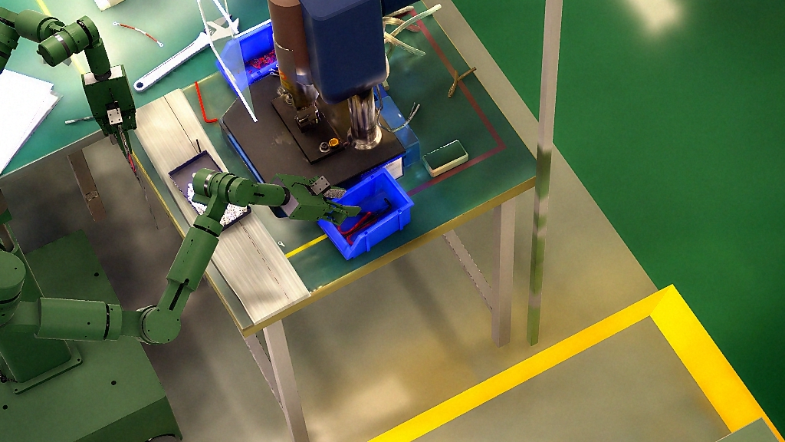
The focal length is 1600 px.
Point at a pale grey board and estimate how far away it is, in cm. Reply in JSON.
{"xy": [274, 284], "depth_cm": 342.3}
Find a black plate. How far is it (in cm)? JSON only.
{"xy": [317, 133], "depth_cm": 352.1}
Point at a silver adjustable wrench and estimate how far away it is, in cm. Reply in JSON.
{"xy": [166, 68], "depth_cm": 373.3}
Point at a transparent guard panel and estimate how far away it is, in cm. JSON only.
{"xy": [217, 37], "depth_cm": 335.9}
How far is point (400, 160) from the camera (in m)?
3.51
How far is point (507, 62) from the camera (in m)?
4.70
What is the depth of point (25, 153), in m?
3.64
